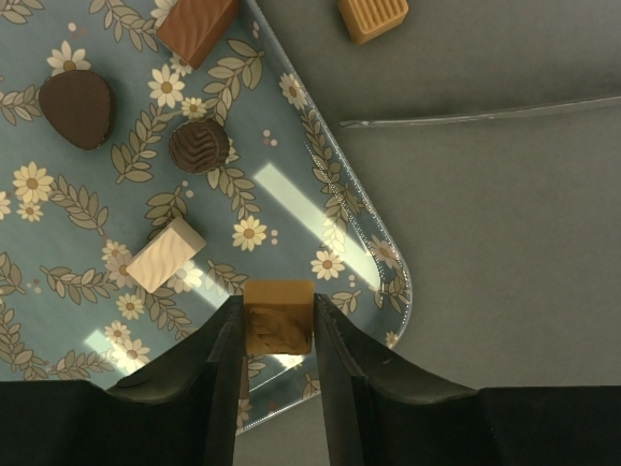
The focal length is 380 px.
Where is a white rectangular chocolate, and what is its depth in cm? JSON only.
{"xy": [161, 248], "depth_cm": 18.5}
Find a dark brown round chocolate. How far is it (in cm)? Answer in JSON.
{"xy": [185, 145], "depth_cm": 17.0}
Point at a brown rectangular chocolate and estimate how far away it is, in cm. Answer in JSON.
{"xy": [195, 10], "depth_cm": 16.0}
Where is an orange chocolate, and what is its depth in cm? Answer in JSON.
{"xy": [288, 309], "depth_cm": 13.5}
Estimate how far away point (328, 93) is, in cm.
18.8
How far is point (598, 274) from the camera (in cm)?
20.5
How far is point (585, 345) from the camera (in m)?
0.21
